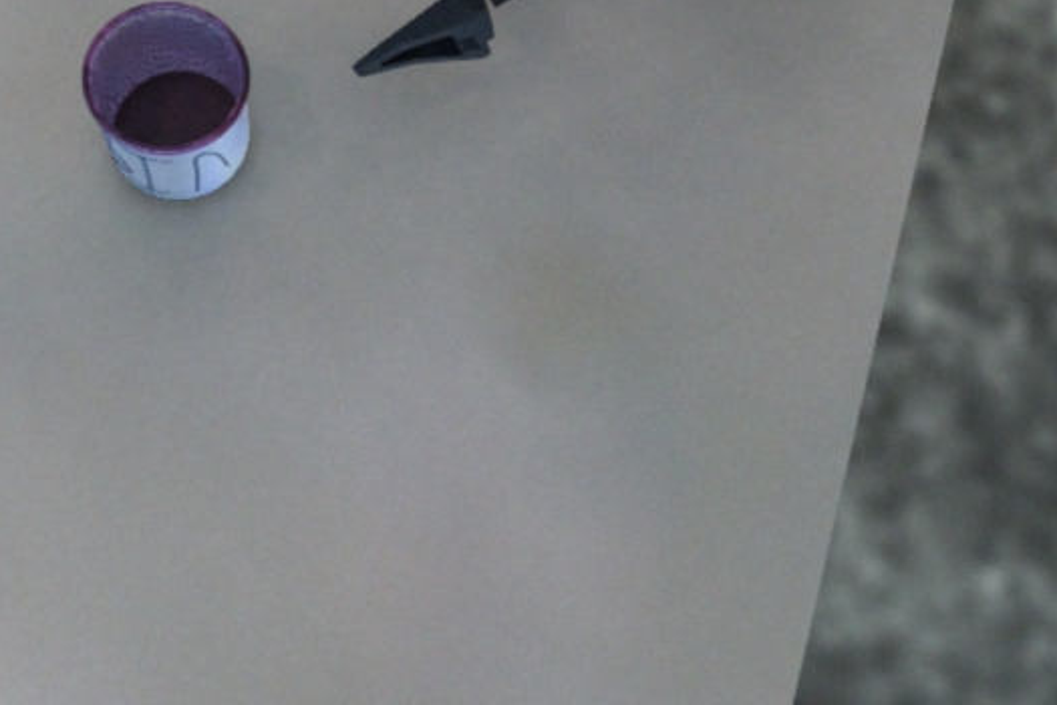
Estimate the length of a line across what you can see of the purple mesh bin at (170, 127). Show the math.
Actual size ≈ 8.5 cm
Edge pixels: (86, 101), (245, 101)
Apparent size = 245 - 86 = 159 px
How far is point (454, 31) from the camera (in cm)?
92.1
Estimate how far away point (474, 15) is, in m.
0.913
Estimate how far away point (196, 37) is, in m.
0.958
